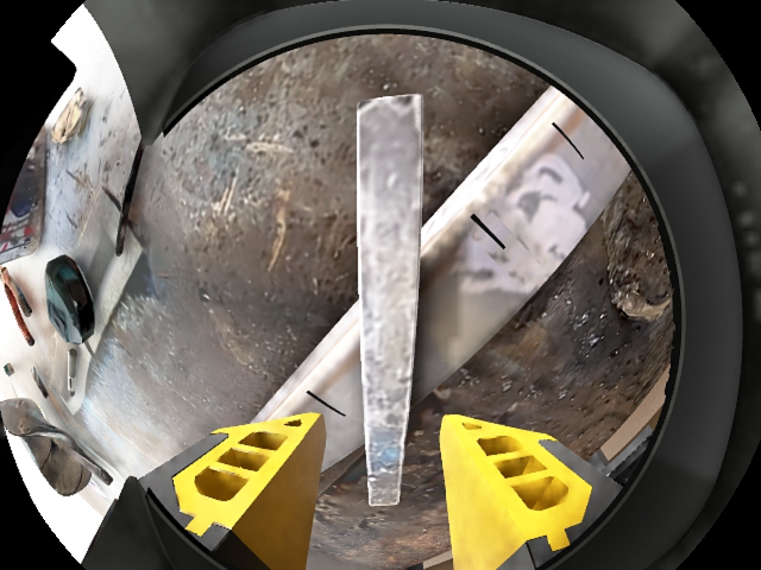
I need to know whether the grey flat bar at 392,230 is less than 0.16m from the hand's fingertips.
Yes.
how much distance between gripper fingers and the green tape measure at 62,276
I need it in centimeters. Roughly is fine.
29cm.
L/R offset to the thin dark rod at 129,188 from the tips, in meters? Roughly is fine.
Left 0.17m.
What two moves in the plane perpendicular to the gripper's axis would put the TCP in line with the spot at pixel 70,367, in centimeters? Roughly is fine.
Left 38cm and down 8cm.
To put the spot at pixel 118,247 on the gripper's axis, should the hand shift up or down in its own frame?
Up.
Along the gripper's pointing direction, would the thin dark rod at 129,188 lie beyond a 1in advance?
Yes.
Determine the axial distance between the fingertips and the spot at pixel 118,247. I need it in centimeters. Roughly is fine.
7cm.
